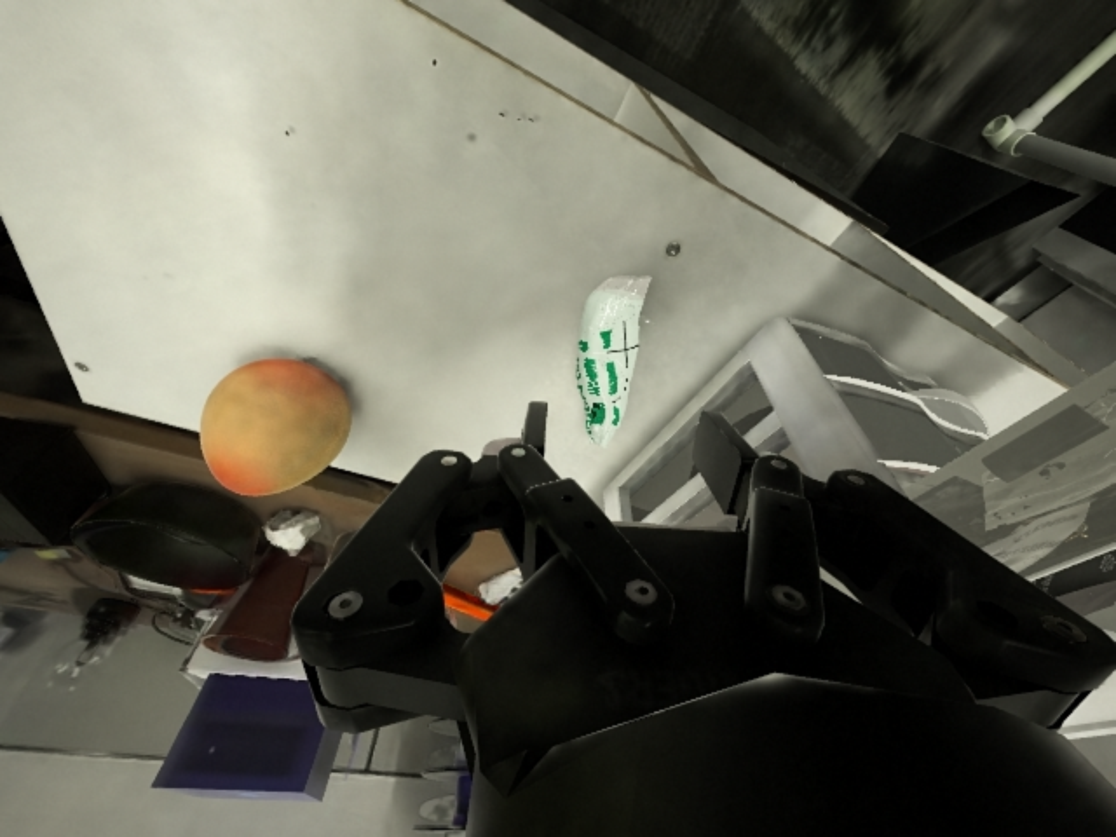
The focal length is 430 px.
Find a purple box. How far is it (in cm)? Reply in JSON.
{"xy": [276, 724], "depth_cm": 51.2}
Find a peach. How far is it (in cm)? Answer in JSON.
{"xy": [262, 401], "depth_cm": 22.8}
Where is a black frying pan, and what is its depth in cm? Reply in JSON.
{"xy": [199, 536], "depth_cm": 45.9}
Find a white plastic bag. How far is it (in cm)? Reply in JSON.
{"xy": [605, 361], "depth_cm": 23.9}
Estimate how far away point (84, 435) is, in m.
0.436
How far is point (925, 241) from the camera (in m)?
0.876
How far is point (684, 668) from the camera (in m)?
0.066
